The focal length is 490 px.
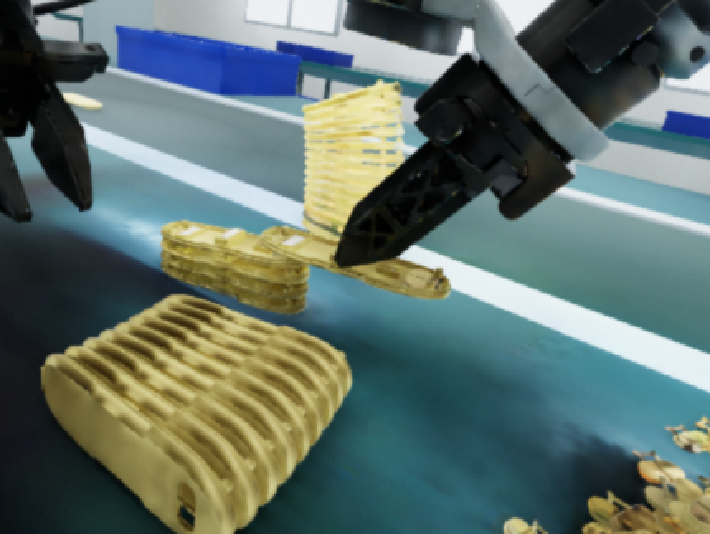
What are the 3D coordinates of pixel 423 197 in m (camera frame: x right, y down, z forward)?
(0.027, -0.028, 0.189)

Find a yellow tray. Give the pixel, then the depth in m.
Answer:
[304,243], 0.253 m

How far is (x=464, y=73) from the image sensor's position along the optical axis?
0.18 metres

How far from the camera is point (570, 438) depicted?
0.768 feet

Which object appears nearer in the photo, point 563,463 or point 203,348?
point 203,348

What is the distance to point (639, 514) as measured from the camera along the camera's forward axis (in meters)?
0.19

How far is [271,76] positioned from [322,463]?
1.21 metres

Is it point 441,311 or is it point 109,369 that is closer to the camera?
point 109,369

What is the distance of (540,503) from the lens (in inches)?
7.79

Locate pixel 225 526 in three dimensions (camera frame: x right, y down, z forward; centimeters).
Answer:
(-3.6, 7.2, 14.3)

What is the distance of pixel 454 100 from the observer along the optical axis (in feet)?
0.58

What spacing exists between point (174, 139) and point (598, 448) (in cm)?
61.5

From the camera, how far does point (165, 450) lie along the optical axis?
0.15 metres

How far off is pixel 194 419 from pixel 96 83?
108.1cm

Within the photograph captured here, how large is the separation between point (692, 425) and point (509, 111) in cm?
20.1

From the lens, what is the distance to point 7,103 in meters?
0.23

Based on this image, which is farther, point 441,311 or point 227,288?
point 441,311

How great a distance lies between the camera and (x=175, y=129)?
2.350 ft
